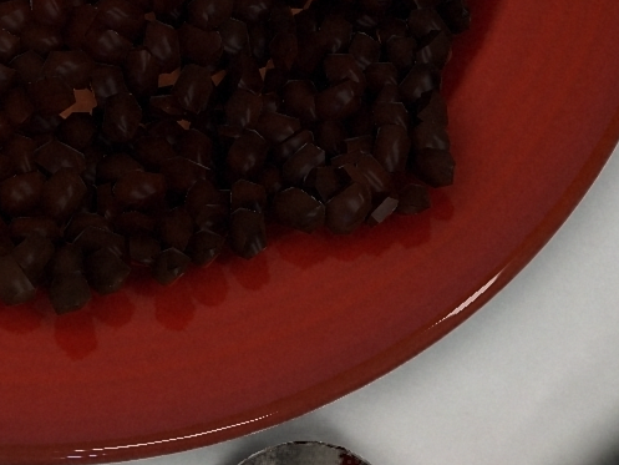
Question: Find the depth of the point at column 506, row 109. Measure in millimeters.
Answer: The depth is 255 millimetres.

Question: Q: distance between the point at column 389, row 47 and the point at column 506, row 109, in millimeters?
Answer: 27 millimetres or so.

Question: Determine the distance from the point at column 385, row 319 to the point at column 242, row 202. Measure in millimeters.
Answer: It comes to 34 millimetres.

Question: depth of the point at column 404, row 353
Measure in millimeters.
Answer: Maybe 233 millimetres.

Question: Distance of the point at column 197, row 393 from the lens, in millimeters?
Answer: Roughly 228 millimetres.

